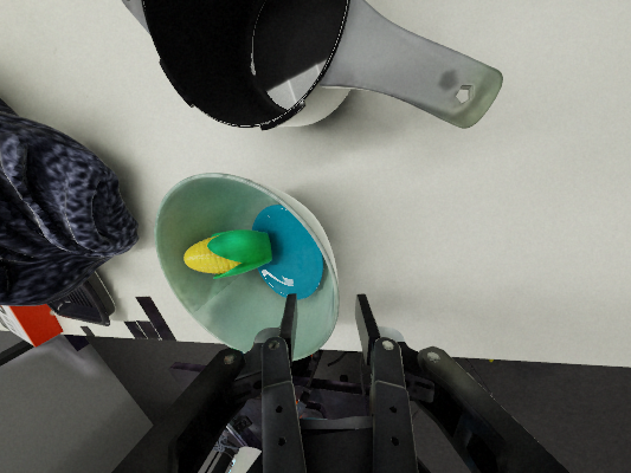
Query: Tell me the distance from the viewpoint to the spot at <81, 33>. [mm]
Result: ~238mm.
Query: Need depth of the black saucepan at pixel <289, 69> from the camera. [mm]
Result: ~179mm.
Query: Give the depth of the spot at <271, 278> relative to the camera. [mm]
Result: ~248mm.
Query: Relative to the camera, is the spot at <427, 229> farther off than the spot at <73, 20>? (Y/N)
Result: N.
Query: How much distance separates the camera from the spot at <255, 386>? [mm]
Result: ~99mm.
